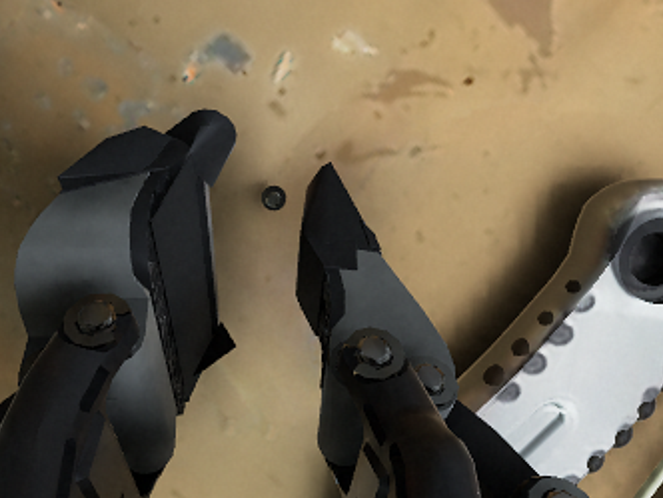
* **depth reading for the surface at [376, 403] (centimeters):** 7.9
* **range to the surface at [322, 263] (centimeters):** 10.6
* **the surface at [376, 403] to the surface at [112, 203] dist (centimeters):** 4.7
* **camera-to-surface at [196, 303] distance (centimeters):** 11.4
